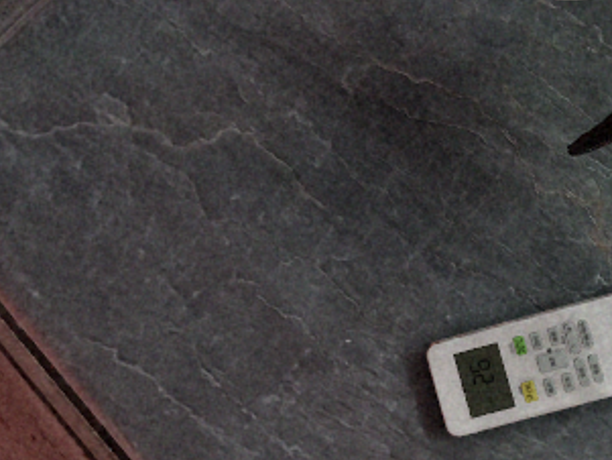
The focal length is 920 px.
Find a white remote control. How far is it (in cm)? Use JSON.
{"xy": [499, 383], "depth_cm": 52.2}
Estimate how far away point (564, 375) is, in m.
0.517
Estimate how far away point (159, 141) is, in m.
0.576
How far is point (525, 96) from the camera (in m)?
0.553
